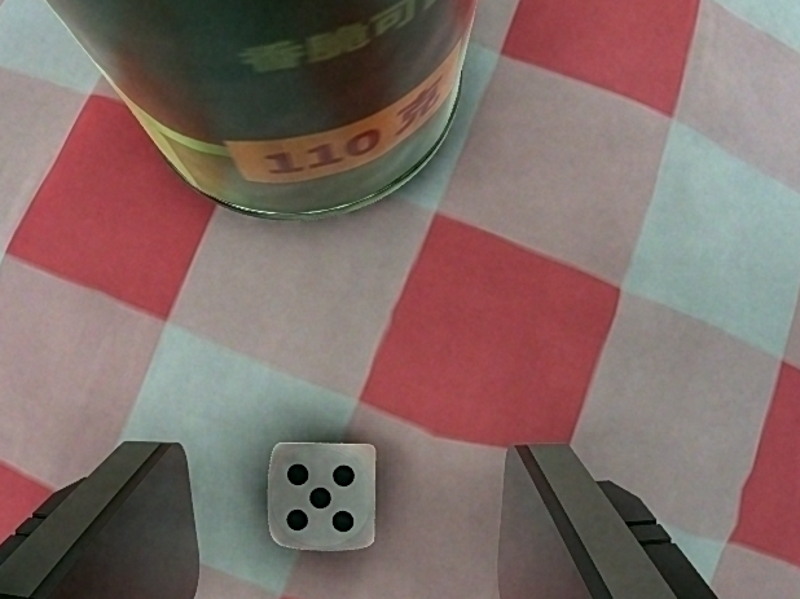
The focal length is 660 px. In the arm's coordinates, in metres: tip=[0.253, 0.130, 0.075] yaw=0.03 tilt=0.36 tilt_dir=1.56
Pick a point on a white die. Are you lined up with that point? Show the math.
White die: at (311, 488)
Where the gripper would land: (351, 507)
Error right in the picture ≈ -0.007 m
Error up in the picture ≈ 0.003 m
Picture right, in the arm's axes = (cos(yaw), sin(yaw)) = (cos(0.03), sin(0.03)) = (1.000, 0.030)
Picture up, in the arm's axes = (-sin(yaw), cos(yaw)) = (-0.030, 1.000)
Move = error right * picture right + error up * picture up = -0.007 * (1.000, 0.030) + 0.003 * (-0.030, 1.000) = (-0.007, 0.003) m
Goal = tip + move = (0.253, 0.130) + (-0.007, 0.003) = (0.246, 0.133) m
Distance to move = sqrt((-0.007)^2 + 0.003^2) = 0.008 m
Lined up (within 0.02 m)? 0.008 < 0.02, so yes
